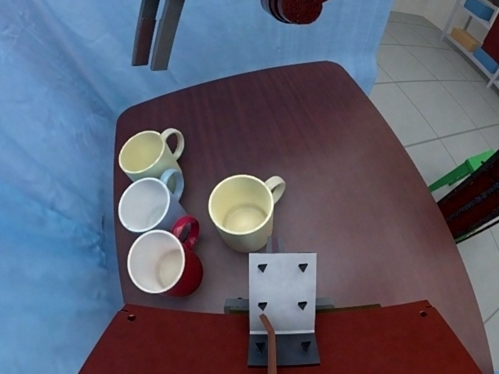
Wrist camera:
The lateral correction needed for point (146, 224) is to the left.
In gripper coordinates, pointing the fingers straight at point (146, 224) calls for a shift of 8.2 inches left and 2.0 inches down.
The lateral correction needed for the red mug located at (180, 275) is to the left.
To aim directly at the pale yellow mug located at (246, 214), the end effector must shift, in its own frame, down.
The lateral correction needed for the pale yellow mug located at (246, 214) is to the left.
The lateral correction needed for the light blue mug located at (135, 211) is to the left.
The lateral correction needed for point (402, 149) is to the right.
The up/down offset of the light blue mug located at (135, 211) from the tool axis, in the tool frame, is 0.6 inches down.
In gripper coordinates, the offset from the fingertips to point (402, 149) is 11.0 inches right, 2.7 inches up and 11.0 inches forward.
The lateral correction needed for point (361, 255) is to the right.
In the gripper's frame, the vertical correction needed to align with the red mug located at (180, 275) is 2.4 inches down.
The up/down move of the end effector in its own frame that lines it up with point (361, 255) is 3.6 inches down.
